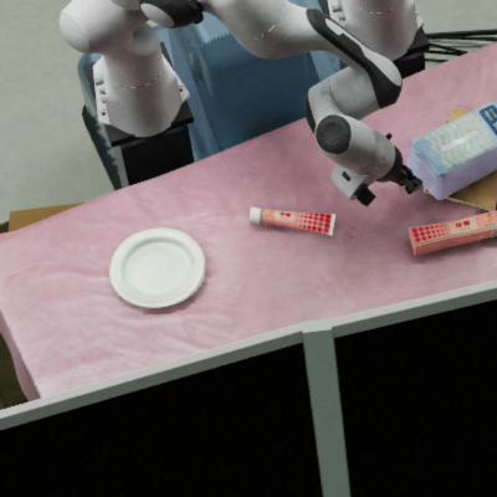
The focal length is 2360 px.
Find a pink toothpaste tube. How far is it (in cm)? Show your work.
Pixel: (316, 221)
Endpoints: (259, 219), (334, 224)
Size in pixels = √((334 - 259)² + (224 - 219)²) = 75 px
Actual size ≈ 14.3 cm
Distance from the camera = focal length × actual size / size in pixels = 2360 × 14.3 / 75 = 450.0 cm
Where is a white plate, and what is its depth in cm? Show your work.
Pixel: (149, 282)
Endpoints: (109, 268), (205, 268)
Size in pixels = 205 - 109 = 96 px
Actual size ≈ 18.4 cm
Distance from the camera = focal length × actual size / size in pixels = 2360 × 18.4 / 96 = 452.3 cm
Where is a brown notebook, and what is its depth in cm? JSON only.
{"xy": [480, 198], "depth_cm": 455.5}
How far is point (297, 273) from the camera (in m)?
4.490
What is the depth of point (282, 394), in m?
3.362
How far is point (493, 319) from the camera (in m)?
3.336
